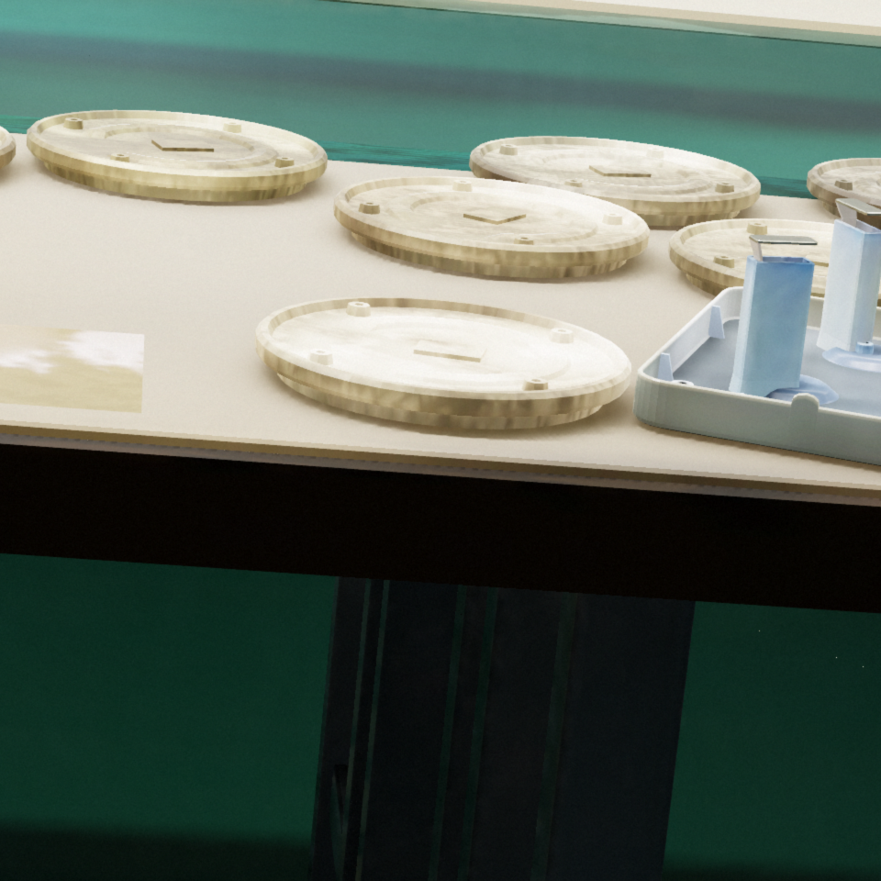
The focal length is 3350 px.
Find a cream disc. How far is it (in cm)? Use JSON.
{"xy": [493, 352], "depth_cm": 103.0}
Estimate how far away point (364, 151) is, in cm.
137.2
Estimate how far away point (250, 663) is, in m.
2.960
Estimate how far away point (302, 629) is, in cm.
306.3
